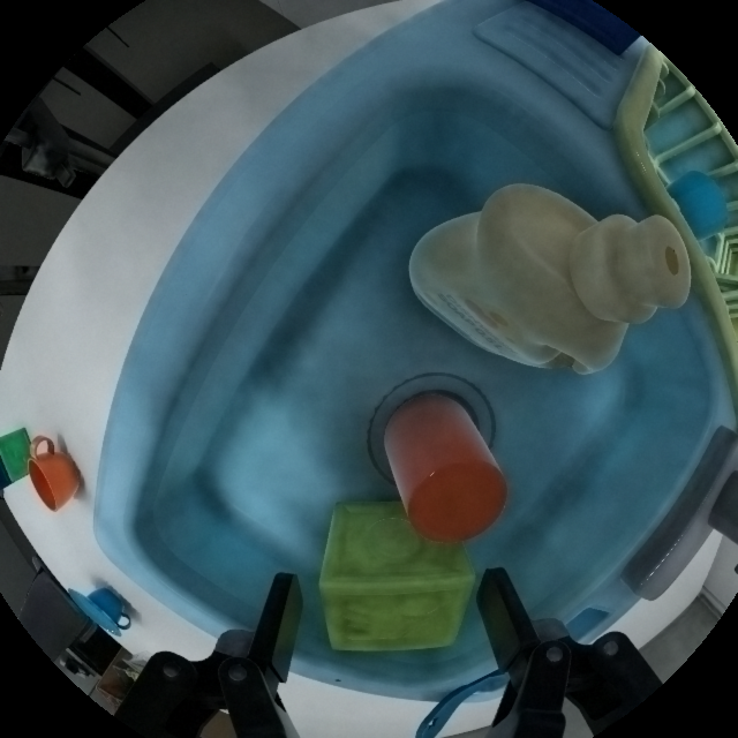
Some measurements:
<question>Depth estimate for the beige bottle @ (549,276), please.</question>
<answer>around 4.2 cm</answer>
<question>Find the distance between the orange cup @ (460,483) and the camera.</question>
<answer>around 7.6 cm</answer>
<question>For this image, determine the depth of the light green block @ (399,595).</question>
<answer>around 8.3 cm</answer>
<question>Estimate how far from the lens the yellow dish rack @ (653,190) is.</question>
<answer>around 4.5 cm</answer>
